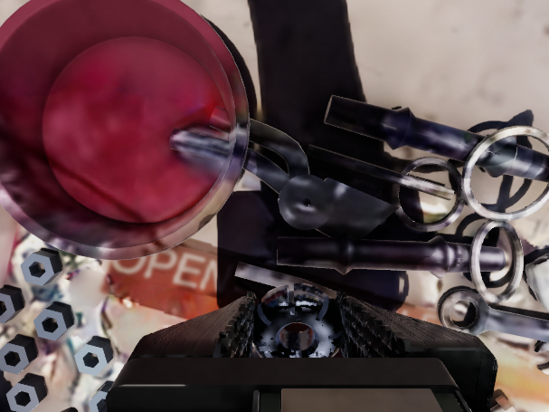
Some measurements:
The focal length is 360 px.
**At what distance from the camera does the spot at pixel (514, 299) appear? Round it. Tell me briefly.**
The camera depth at the spot at pixel (514, 299) is 8in.

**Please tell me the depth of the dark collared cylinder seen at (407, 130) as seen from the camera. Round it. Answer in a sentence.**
The camera sees the dark collared cylinder seen at (407, 130) at a depth of 7in.

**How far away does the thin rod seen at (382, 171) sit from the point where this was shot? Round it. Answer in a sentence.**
The estimated depth of the thin rod seen at (382, 171) from the camera is 7in.

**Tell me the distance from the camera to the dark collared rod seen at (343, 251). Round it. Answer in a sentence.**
Looking through the camera, the dark collared rod seen at (343, 251) is about 7in away.

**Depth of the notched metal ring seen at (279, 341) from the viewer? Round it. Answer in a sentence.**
The notched metal ring seen at (279, 341) sits 6in from the camera.

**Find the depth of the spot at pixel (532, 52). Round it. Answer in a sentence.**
The spot at pixel (532, 52) lies at roughly 8in from the camera.

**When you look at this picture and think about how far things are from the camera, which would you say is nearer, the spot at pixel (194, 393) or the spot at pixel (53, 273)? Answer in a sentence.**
Between the spot at pixel (53, 273) and the spot at pixel (194, 393), the nearer to the camera turns out to be the spot at pixel (194, 393).

